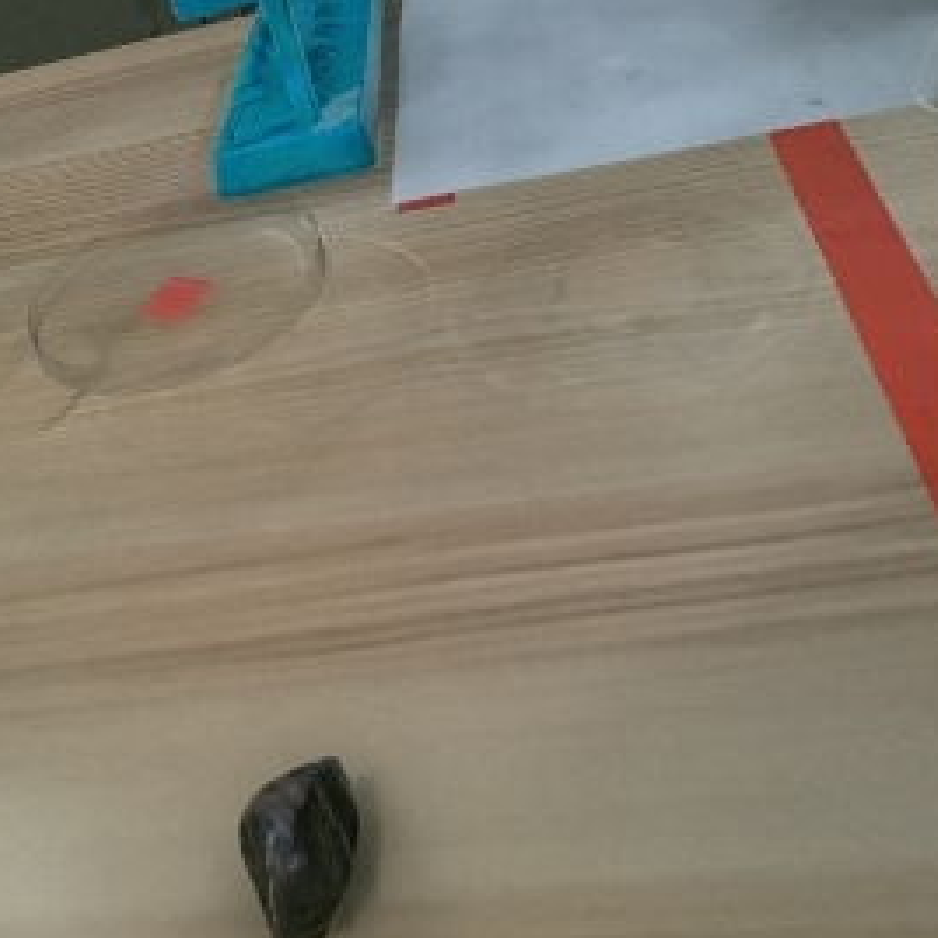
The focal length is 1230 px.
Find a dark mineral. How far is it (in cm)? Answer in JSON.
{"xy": [316, 852], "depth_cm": 20.2}
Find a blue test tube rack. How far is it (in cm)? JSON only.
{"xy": [278, 120], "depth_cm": 44.1}
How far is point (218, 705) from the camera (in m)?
0.26
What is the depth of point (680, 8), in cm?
46.3
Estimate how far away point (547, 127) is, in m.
0.42
